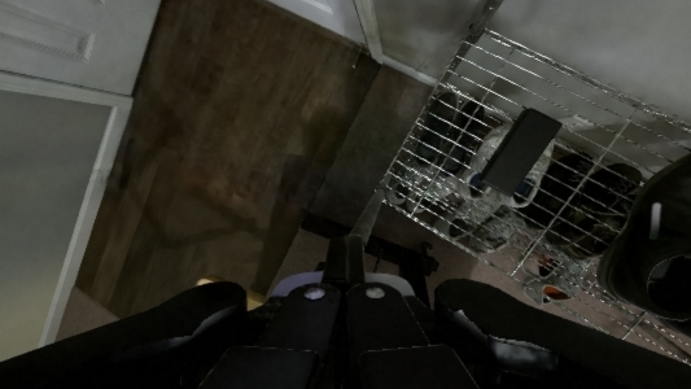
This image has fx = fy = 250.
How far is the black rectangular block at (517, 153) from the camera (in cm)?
44.2
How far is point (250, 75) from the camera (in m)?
1.227
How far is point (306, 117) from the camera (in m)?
1.194
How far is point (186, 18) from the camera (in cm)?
126.4
